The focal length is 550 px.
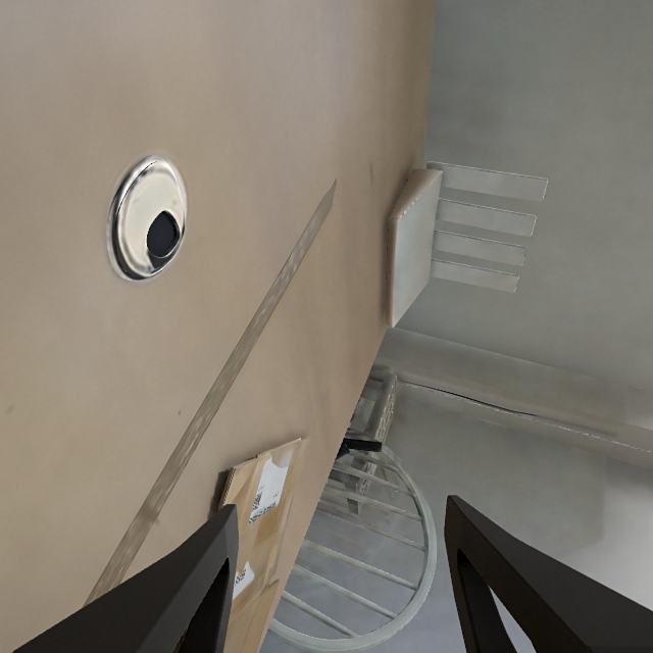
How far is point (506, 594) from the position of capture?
10.7cm

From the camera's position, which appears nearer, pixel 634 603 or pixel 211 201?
pixel 634 603

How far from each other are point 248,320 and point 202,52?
0.602ft

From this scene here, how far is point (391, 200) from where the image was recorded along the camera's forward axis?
741 millimetres

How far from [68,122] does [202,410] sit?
208 millimetres

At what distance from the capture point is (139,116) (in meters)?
0.24

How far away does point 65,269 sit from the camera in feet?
0.72

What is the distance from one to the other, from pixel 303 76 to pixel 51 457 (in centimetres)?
29.3

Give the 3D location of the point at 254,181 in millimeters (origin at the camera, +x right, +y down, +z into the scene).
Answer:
(-46, -94, 353)

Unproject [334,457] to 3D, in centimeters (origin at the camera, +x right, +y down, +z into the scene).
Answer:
(1.1, 19.2, 80.4)

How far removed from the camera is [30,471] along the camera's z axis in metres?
0.23

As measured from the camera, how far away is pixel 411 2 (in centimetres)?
59.6

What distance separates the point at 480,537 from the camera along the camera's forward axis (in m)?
0.12

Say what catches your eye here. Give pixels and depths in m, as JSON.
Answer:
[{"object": "white chair", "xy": [392, 628], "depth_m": 0.965}, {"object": "white router", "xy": [408, 263], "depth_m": 0.837}, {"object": "white oval disc", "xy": [112, 211], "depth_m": 0.234}]

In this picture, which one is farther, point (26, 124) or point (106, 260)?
point (106, 260)

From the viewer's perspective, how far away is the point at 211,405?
37.5 cm

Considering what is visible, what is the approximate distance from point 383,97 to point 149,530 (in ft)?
1.55

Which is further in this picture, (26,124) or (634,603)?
(26,124)
